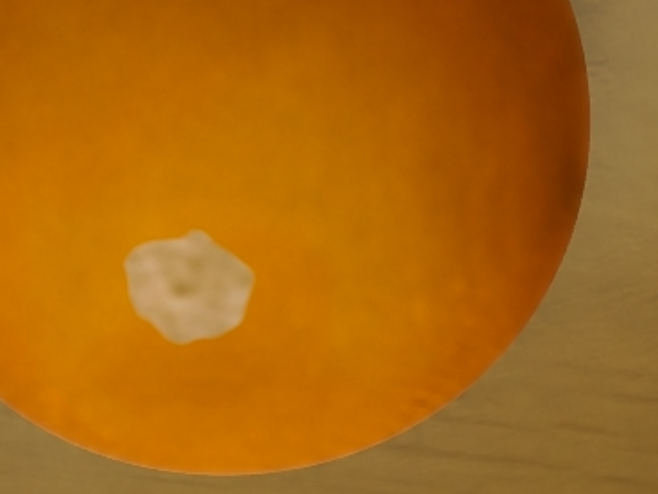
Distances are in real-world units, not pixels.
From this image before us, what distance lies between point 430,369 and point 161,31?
0.043 metres

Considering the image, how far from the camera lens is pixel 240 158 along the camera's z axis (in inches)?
5.38

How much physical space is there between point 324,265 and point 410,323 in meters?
0.011

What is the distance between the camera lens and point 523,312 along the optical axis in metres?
0.159

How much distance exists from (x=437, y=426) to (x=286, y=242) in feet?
0.328

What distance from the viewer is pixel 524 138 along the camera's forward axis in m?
0.147

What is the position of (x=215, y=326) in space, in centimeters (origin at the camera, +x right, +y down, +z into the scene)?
(-1.0, 0.7, 14.6)

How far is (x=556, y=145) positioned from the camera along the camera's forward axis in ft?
0.497

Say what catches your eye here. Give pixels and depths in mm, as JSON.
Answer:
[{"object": "orange", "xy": [322, 67], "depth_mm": 136}]

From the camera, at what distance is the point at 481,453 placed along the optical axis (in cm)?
23.9

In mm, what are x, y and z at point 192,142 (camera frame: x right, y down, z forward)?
(-12, -9, 136)

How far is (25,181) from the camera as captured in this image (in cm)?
14.0

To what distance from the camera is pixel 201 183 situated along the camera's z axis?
0.452ft

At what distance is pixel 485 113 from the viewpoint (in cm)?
14.3
